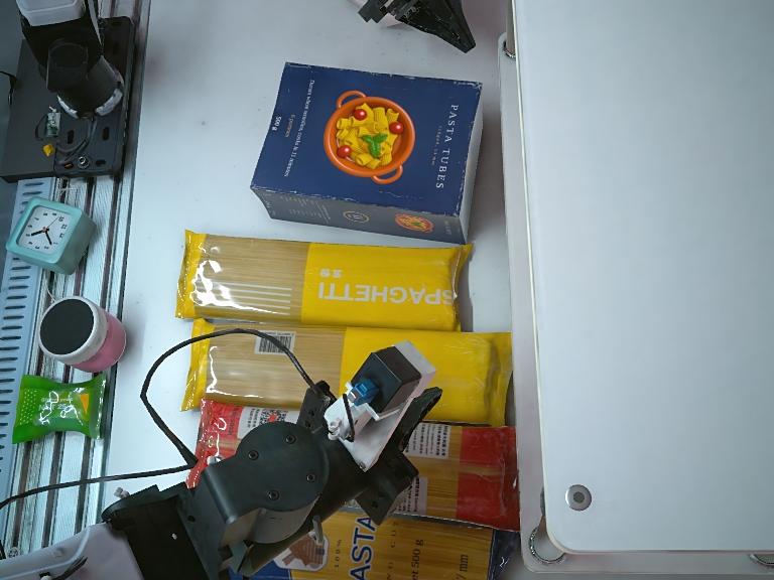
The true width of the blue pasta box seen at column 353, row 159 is 20 cm.
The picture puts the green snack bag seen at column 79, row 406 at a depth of 75 cm.
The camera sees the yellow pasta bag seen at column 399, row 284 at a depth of 74 cm.
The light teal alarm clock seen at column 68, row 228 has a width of 7 cm.
